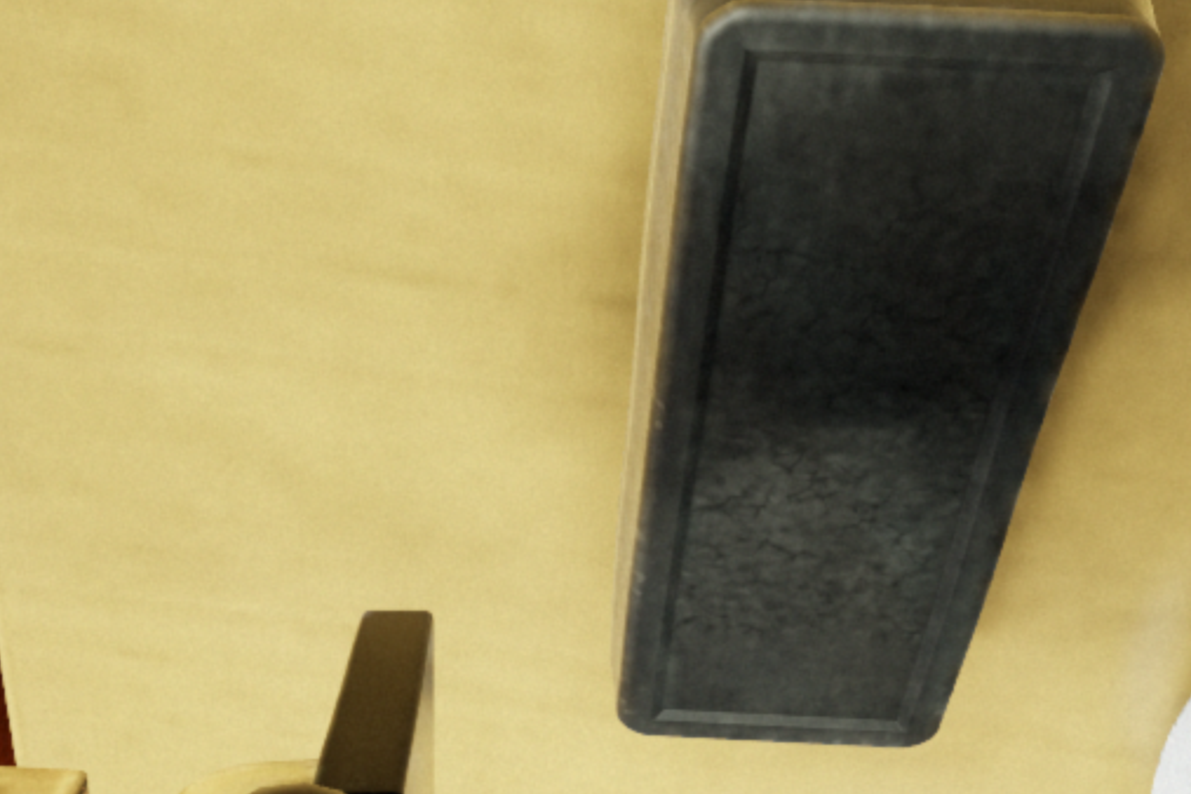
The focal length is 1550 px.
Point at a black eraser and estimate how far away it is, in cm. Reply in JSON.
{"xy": [825, 508], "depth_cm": 20.9}
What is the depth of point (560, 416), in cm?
23.5
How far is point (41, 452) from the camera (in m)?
0.245
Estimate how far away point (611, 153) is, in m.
0.204
